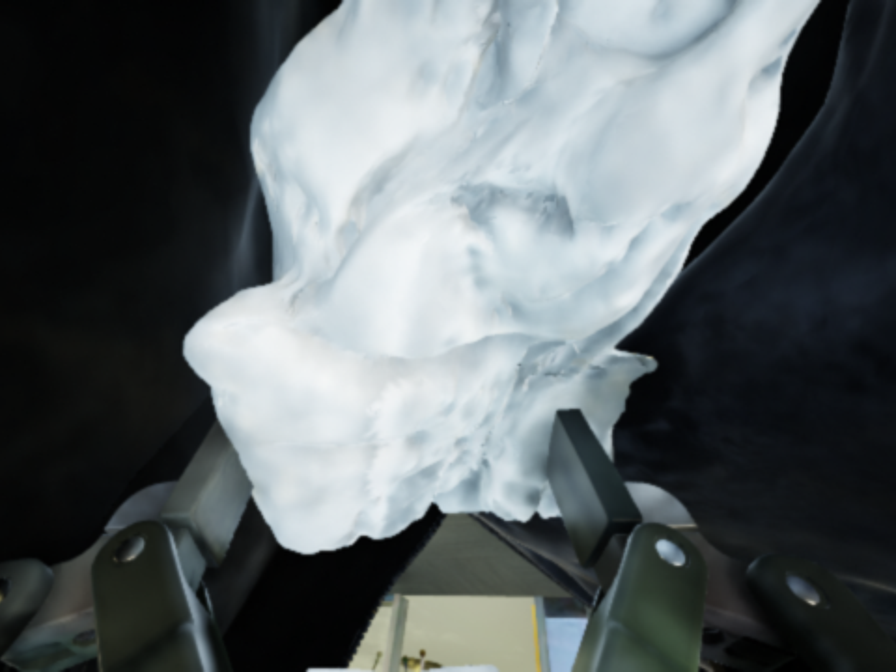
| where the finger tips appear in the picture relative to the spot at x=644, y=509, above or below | above |
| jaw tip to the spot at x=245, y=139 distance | 85 millimetres |
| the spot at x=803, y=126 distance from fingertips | 126 millimetres |
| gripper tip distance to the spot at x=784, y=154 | 124 millimetres |
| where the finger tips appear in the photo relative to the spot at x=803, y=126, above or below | below |
